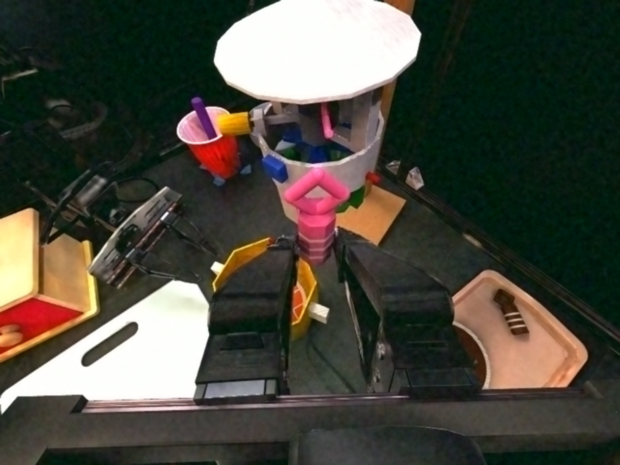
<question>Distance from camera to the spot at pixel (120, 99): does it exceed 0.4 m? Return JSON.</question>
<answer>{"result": true}</answer>
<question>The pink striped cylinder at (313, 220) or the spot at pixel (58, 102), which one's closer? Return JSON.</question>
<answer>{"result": "pink striped cylinder at (313, 220)"}</answer>
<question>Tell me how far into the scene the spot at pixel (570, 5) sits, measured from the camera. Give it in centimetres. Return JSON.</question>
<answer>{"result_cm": 22}</answer>
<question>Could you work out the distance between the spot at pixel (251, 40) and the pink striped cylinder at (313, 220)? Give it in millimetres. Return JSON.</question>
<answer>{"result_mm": 121}</answer>
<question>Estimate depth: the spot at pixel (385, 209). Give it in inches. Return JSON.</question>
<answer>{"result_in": 18}</answer>
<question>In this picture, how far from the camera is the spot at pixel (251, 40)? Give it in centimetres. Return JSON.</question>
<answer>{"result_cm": 15}</answer>
